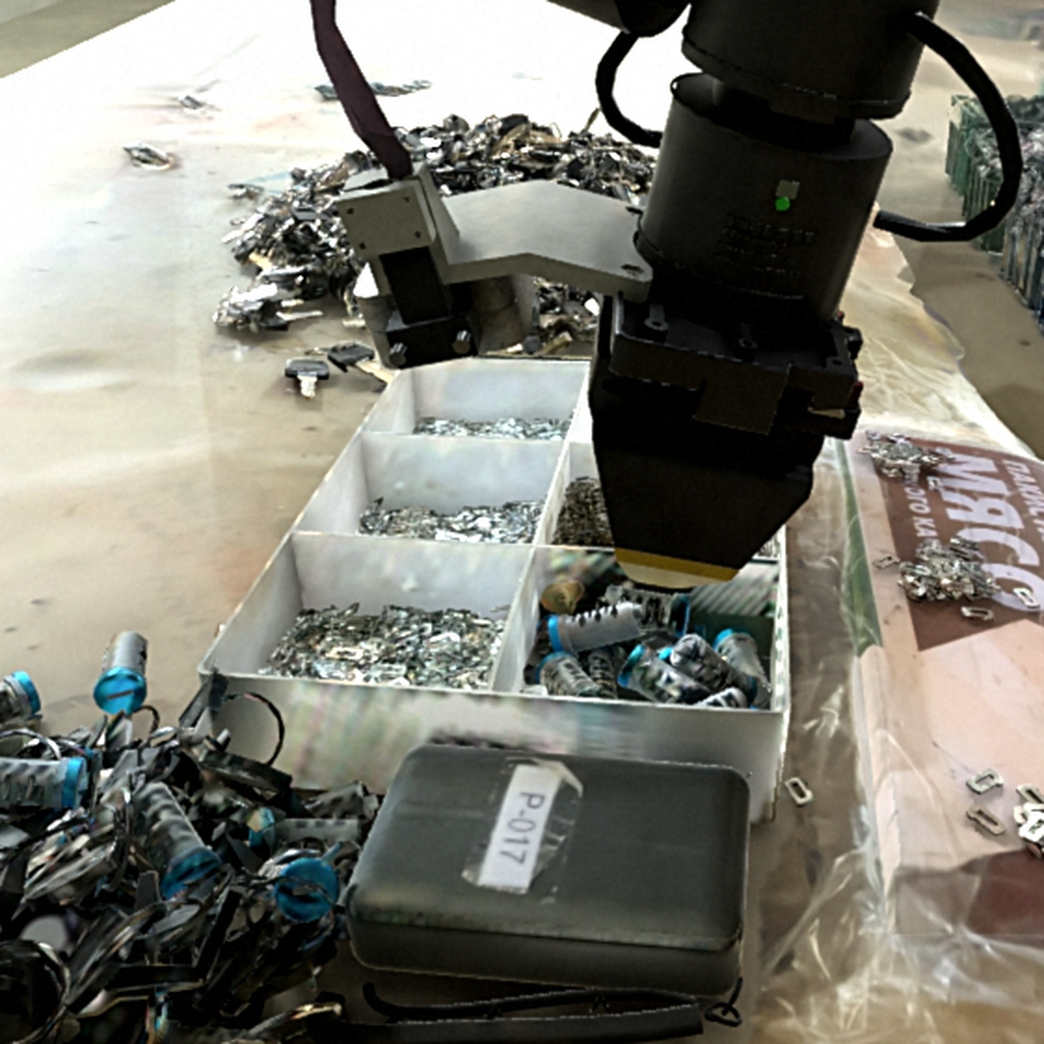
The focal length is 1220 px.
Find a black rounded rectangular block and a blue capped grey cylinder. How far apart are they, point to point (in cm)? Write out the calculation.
Black rounded rectangular block: pixel (654, 838), depth: about 33.0 cm
Blue capped grey cylinder: pixel (590, 635), depth: about 41.5 cm
Gap across the image: about 4.9 cm
Depth gap = 41.5 - 33.0 = 8.5 cm
Straight-line distance = sqrt(gap across the image^2 + depth gap^2) = sqrt(4.9^2 + 8.5^2) = 9.8 cm
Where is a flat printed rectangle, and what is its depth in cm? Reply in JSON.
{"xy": [1011, 713], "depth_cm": 41.3}
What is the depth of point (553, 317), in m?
0.725
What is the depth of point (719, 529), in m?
0.331
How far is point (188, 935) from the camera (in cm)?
28.9
